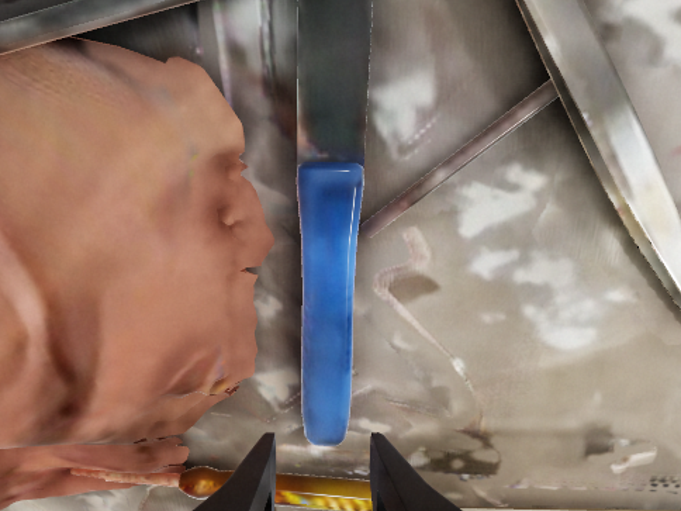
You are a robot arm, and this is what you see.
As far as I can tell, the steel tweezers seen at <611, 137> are 11.1 cm from the camera.
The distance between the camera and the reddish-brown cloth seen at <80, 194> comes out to 10.6 cm.
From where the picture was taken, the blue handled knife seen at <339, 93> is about 10.8 cm away.
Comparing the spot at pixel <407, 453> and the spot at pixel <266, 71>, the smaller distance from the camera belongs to the spot at pixel <266, 71>.
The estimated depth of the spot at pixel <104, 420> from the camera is 13.3 cm.
